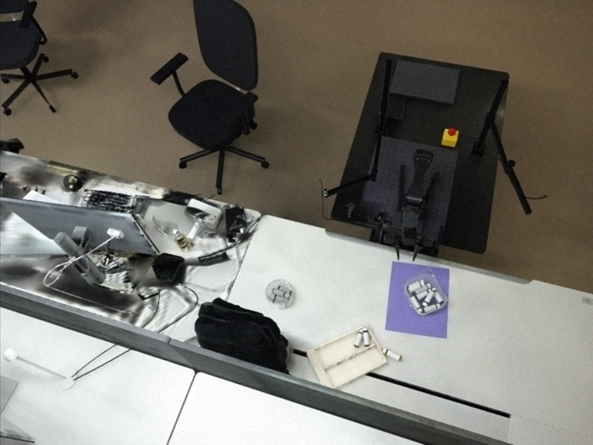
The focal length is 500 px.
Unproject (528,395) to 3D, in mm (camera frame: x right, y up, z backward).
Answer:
(924, -687, -1978)

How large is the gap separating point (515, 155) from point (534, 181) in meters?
0.231

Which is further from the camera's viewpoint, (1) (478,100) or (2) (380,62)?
(2) (380,62)

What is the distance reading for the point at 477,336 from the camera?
2105 mm

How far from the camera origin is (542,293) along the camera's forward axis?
7.128 ft

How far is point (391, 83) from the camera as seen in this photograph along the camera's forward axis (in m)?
2.763

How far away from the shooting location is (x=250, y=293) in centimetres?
227.8

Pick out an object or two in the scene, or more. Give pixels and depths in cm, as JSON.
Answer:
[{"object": "wooden tray", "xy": [351, 363], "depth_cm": 208.9}, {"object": "black rectangular box", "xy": [238, 222], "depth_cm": 241.2}, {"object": "clear plastic box", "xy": [420, 294], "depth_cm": 214.3}, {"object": "laptop computer", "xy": [441, 88], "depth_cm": 272.2}]

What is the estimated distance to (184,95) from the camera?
322.8 cm

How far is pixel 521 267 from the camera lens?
9.817ft

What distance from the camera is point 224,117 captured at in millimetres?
2829

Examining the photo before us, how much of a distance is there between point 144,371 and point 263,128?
2.066m

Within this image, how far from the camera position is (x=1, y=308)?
2.337 m

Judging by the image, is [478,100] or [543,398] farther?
[478,100]

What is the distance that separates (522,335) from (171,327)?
4.970 feet

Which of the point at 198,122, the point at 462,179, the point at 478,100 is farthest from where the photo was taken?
the point at 198,122

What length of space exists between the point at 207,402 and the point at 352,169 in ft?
4.240

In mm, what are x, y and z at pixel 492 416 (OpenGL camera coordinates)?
(768, -762, -1951)
